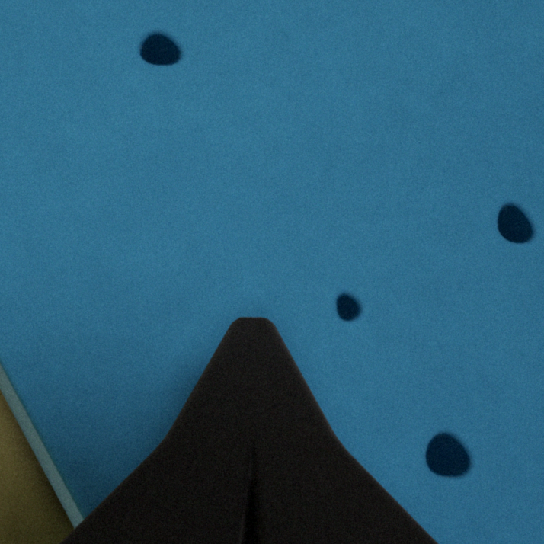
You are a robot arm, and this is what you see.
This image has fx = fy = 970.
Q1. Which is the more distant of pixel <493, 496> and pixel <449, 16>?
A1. pixel <449, 16>

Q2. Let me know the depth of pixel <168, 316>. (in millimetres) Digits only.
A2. 153

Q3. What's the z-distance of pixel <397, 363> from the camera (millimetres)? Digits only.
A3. 160

